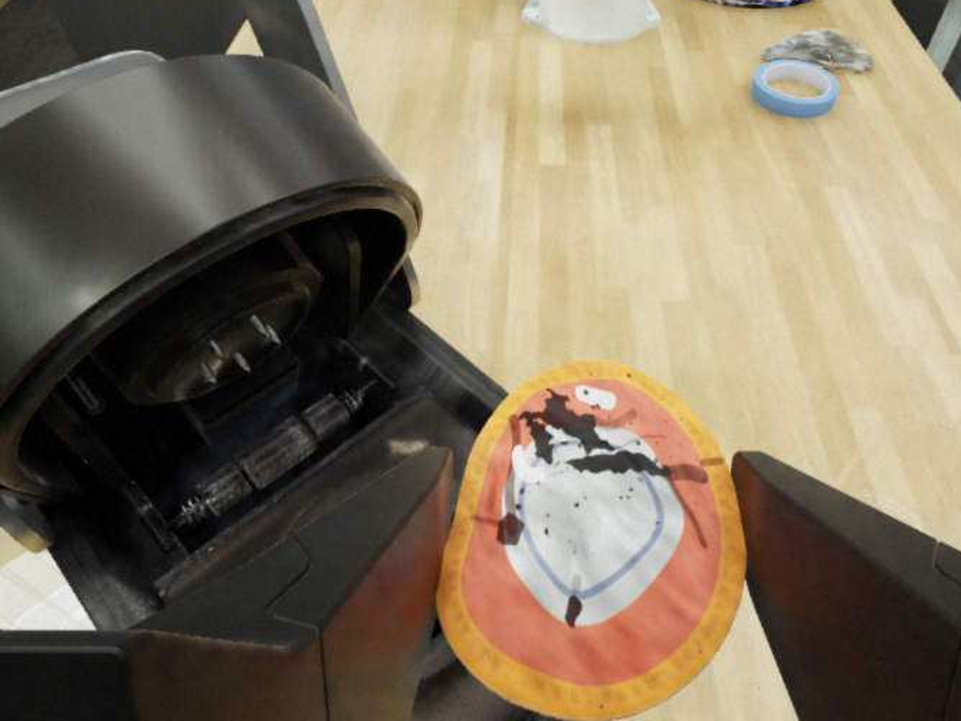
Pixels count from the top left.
To fit around the coffee capsule at x=567, y=561, the fingers should spread 4.2cm.
The coffee capsule at x=567, y=561 has a depth from the camera of 9.9cm.
